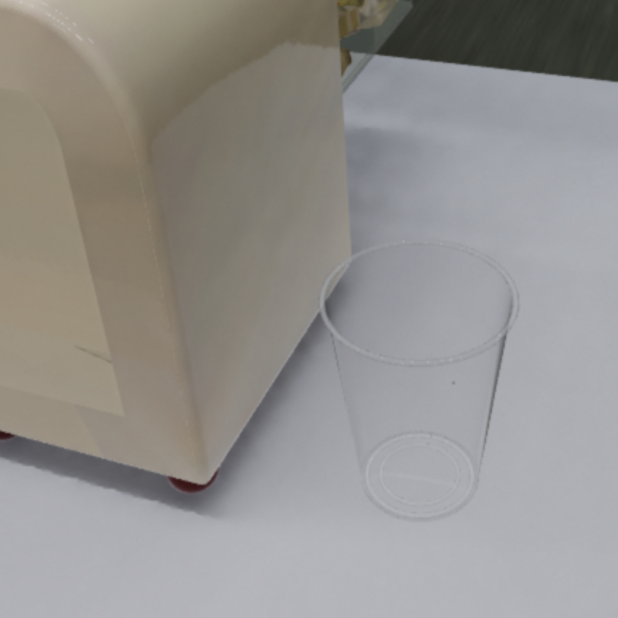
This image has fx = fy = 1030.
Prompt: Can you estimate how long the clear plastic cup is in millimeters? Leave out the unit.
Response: 107

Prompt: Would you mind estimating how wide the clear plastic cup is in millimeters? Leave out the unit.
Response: 59

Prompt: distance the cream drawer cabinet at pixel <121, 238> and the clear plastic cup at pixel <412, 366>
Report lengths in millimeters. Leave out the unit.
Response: 104

